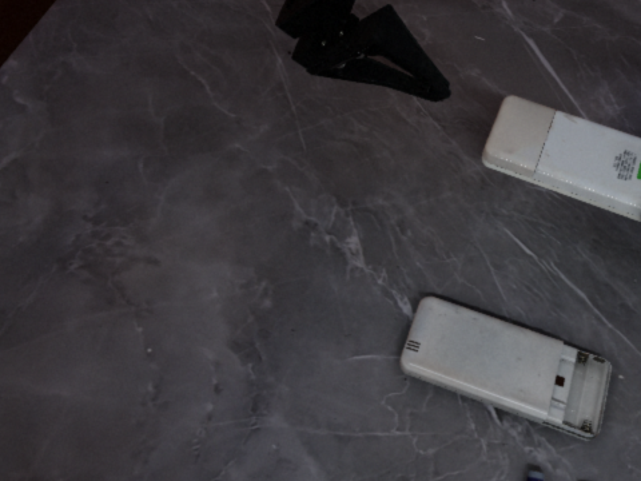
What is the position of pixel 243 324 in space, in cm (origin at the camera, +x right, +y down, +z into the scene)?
(-5.1, 5.6, 42.7)

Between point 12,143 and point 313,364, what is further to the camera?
point 12,143

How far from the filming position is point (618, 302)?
0.410m

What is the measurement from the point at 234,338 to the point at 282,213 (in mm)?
98

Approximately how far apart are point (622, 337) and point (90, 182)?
40.4cm

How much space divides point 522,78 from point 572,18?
86mm

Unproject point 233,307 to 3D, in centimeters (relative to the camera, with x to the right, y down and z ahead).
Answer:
(-5.9, 4.6, 43.3)

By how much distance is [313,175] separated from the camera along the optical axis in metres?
0.471

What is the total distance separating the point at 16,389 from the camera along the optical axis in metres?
0.424

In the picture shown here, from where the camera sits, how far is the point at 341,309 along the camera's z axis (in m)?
0.426

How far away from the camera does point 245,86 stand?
20.13 inches

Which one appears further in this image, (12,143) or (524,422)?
(12,143)

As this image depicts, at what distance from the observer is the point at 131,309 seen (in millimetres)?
439

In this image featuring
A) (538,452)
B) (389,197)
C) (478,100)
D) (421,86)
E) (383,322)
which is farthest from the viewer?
(478,100)

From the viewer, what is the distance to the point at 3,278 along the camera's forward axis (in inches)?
18.00

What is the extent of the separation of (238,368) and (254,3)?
0.328 metres

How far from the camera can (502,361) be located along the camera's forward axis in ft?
1.261
